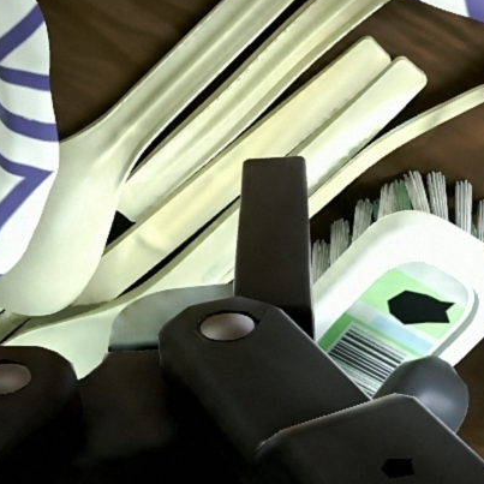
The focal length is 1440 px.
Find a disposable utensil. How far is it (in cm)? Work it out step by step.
Location: (209, 123)
Endpoints: (233, 73), (265, 109)
Size in pixels = √((265 - 233)² + (109 - 73)²) = 48 px
True size ≈ 1.1 cm
Depth = focal length · true size / size in pixels = 1440 · 1.1 / 48 = 33.0 cm
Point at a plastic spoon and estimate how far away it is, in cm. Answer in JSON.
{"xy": [66, 235], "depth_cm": 33.1}
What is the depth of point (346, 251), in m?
0.327
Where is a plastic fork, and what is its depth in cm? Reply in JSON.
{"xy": [478, 95], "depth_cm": 31.9}
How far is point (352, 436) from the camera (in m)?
0.100
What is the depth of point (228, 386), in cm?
11.4
